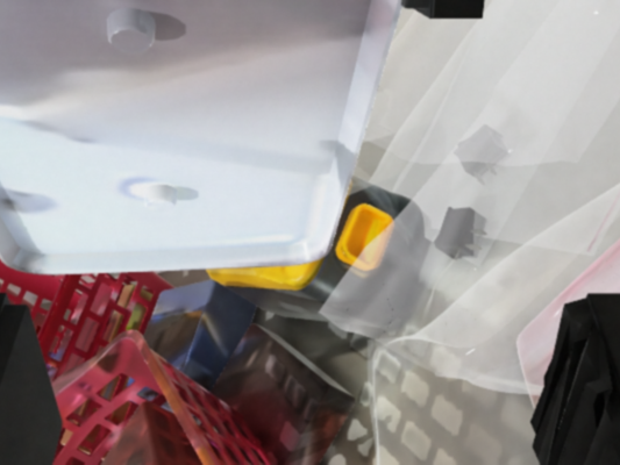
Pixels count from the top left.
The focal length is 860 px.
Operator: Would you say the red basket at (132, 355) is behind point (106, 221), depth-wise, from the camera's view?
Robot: Yes
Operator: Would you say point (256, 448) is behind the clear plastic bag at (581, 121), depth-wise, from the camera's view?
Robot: Yes
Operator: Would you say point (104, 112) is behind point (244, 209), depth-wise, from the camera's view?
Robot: No
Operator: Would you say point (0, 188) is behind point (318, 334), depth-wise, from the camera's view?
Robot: No
